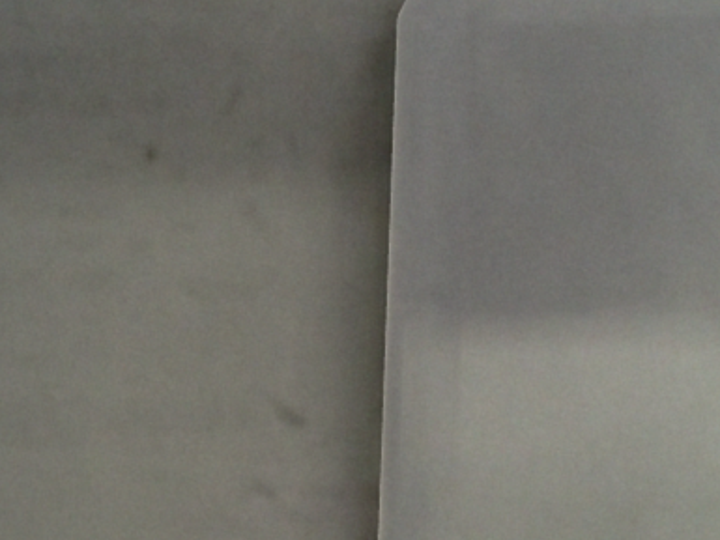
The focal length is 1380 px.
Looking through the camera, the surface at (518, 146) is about 5.0 inches away.
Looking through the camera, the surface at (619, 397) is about 5.1 inches away.
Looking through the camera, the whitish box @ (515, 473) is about 5.2 inches away.
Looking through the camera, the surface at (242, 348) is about 6.5 inches away.
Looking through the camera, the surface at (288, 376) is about 6.5 inches away.
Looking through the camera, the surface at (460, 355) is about 5.1 inches away.
